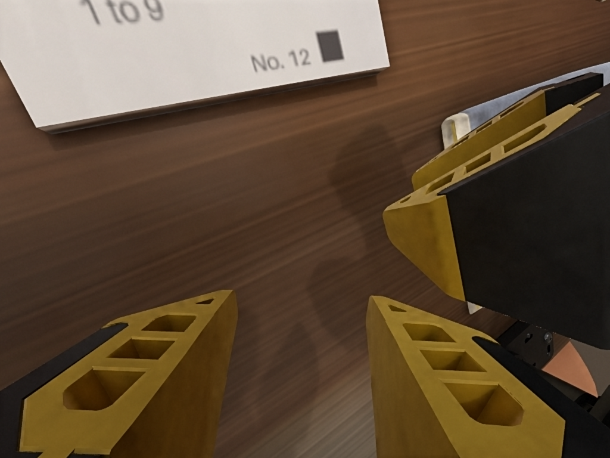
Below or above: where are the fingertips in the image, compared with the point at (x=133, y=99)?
Below.

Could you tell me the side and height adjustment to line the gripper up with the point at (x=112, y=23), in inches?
3.2 inches to the left, then 3.6 inches up.

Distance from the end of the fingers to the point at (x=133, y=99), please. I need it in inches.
4.4 inches.

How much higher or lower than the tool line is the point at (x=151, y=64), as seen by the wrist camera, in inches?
3.0 inches up.

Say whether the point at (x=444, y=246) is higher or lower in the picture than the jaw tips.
Higher.

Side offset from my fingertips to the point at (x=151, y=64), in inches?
2.7 inches to the left.

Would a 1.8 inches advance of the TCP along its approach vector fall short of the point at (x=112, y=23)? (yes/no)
Yes.

